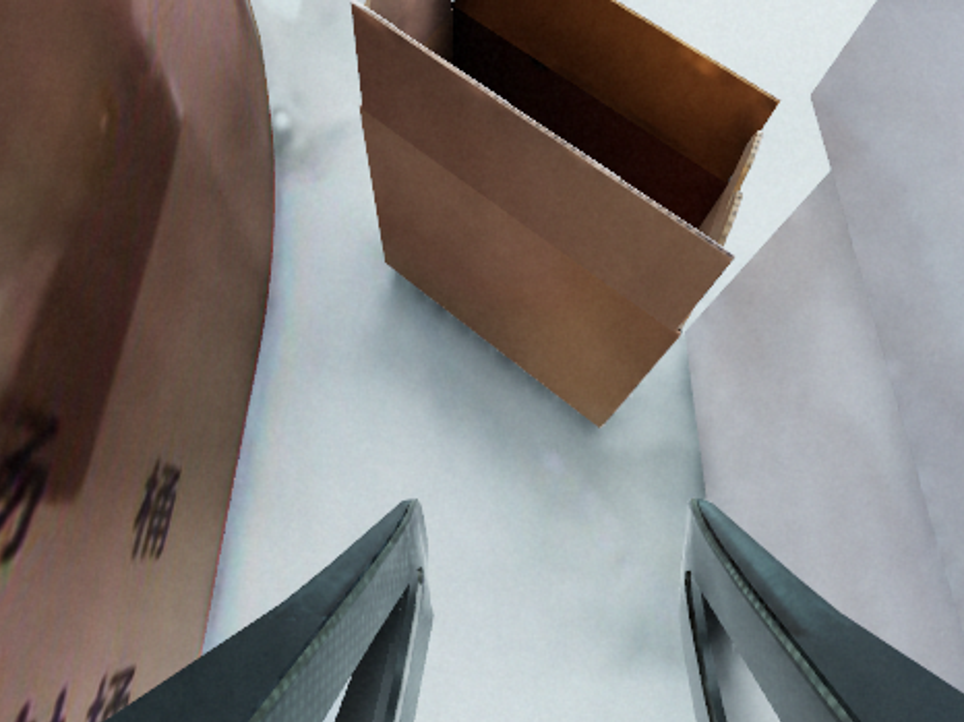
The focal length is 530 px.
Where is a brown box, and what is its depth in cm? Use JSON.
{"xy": [499, 110], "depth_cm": 22.4}
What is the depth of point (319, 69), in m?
0.483
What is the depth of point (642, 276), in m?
0.238
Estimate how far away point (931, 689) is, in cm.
4.9
